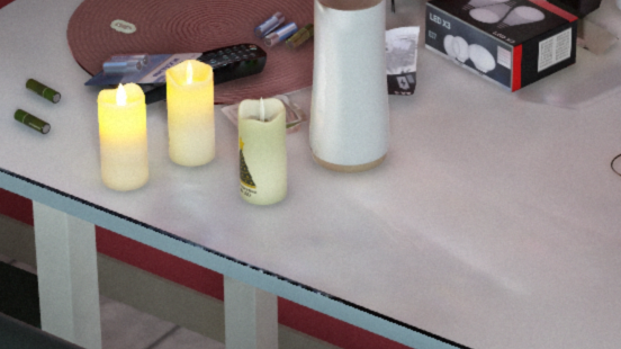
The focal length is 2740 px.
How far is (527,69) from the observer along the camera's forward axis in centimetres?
324.6

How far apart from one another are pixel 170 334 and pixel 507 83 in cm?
118.3

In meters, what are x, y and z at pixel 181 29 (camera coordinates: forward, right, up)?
(3.381, -0.159, 0.178)

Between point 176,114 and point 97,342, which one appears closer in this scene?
point 176,114

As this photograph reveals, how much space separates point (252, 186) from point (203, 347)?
125.3 cm

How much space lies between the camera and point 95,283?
136.38 inches

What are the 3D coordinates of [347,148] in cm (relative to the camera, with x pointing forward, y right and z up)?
(307.1, 4.1, 3.0)

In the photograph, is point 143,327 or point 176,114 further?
point 143,327

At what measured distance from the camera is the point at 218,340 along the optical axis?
425.8 centimetres

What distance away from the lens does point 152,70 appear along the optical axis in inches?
127.61

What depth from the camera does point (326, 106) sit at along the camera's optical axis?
305.6 centimetres

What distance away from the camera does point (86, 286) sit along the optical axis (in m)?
3.449

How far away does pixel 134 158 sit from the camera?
304.4cm

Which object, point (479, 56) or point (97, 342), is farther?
point (97, 342)

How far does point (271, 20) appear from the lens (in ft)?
11.058

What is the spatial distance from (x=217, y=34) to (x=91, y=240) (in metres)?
0.306

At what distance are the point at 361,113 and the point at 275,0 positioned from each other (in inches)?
17.02
